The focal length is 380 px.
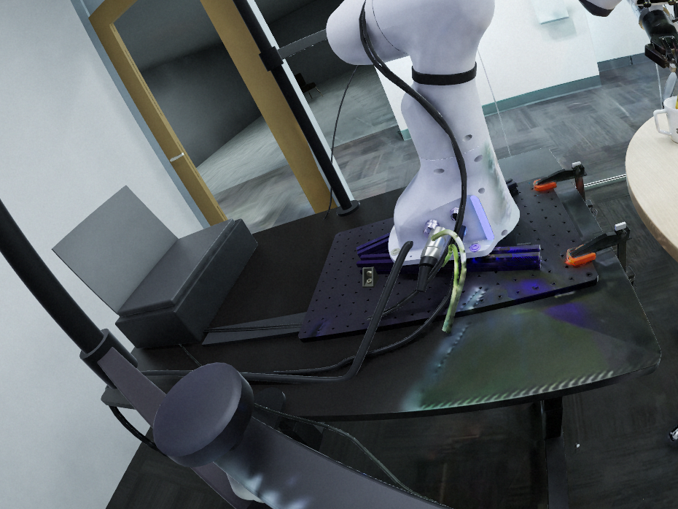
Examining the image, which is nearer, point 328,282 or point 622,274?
point 622,274

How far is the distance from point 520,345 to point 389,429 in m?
0.990

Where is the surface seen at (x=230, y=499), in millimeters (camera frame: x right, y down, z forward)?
(-43, 100, 128)

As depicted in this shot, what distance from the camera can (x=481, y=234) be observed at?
52.0 cm

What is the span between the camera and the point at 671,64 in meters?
0.490

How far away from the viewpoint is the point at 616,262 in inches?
16.75

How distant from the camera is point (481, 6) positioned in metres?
0.328

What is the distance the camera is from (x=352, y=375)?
49.3 centimetres

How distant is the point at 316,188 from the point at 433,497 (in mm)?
1659

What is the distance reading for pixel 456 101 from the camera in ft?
1.419

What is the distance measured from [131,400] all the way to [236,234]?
73.0cm

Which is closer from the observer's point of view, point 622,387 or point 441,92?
point 441,92

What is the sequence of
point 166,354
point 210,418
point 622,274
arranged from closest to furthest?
1. point 210,418
2. point 622,274
3. point 166,354

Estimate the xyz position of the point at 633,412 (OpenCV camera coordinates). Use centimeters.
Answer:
(90.7, 49.1, 85.3)

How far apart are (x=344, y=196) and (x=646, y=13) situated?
2.826ft

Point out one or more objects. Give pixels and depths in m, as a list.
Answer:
- black cord (382, 350): 0.503 m
- grey box (142, 277): 0.880 m

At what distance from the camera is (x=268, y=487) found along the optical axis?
95 mm

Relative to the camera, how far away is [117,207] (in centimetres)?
89.5
